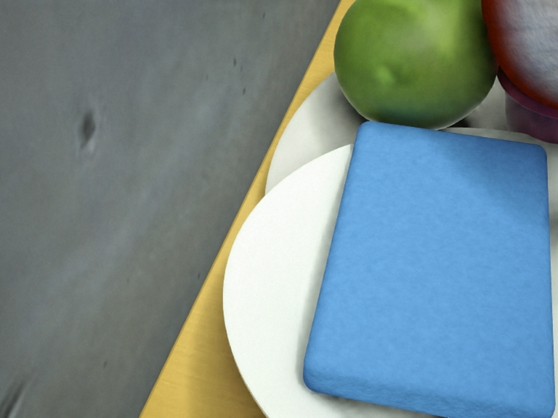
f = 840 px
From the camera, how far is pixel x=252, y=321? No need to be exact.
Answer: 27 centimeters
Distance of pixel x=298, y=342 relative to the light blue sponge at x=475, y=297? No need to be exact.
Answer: 6 centimeters
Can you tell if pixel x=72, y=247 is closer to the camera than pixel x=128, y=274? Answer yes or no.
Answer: Yes
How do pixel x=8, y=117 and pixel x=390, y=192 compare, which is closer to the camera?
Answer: Pixel x=8, y=117
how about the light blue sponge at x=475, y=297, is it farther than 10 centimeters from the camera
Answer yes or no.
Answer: Yes
